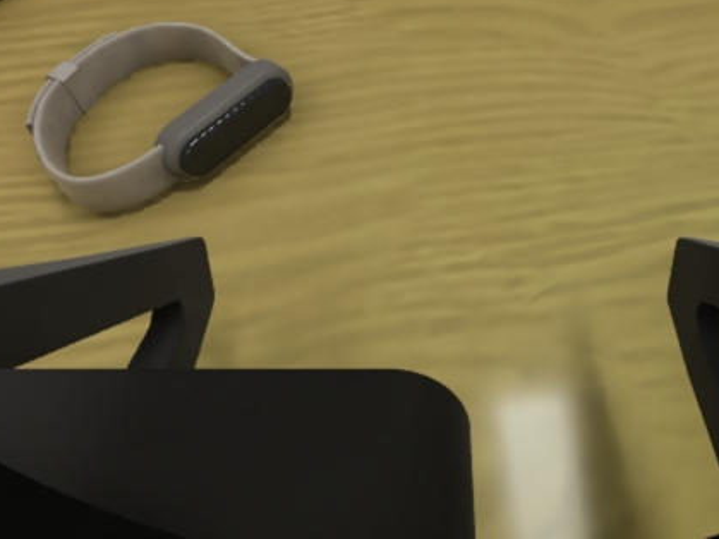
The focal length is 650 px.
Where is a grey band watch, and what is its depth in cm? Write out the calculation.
Position in the image: (259, 100)
Edges: (41, 162), (252, 57)
Apparent size = √((252 − 41)² + (162 − 57)²) = 236 px
True size ≈ 6.9 cm
Distance = focal length × true size / apparent size = 650 × 6.9 / 236 = 19.0 cm
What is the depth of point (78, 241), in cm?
19.4
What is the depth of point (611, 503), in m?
0.156
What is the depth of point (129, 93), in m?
0.225
